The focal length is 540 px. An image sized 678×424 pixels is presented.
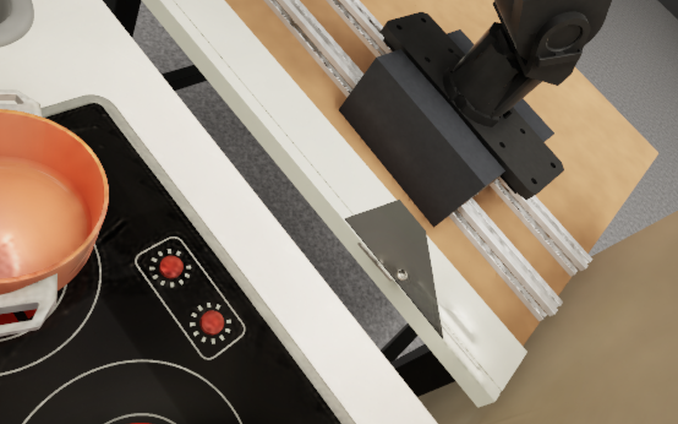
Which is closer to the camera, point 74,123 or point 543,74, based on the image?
point 74,123

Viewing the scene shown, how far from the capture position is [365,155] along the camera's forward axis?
49.1cm

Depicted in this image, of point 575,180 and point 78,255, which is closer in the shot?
point 78,255

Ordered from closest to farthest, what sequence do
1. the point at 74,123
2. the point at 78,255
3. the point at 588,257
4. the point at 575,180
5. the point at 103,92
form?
the point at 78,255 → the point at 74,123 → the point at 103,92 → the point at 588,257 → the point at 575,180

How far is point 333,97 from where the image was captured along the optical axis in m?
0.510

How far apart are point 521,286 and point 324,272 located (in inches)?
25.79

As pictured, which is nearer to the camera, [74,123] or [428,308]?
[74,123]

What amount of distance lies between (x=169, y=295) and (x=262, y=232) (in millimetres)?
70

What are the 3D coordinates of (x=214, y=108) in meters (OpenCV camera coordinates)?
(-0.279, -0.233, 1.191)

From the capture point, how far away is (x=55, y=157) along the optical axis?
259 mm

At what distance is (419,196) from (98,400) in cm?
31.5

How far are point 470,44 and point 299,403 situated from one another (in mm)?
397

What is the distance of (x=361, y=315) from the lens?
1.103 meters

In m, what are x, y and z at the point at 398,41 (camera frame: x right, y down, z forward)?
(0.053, -0.151, 0.469)

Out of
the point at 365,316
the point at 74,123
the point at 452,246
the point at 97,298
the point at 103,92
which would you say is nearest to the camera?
the point at 97,298

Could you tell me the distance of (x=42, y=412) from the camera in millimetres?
223

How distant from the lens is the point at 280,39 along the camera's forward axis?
517 mm

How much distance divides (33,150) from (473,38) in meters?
0.577

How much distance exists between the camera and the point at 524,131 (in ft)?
1.601

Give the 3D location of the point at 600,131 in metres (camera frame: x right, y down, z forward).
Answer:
(0.349, -0.108, 0.723)

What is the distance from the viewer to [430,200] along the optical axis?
47.2 cm

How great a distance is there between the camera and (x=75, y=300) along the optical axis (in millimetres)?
250

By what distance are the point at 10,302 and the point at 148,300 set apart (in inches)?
2.76
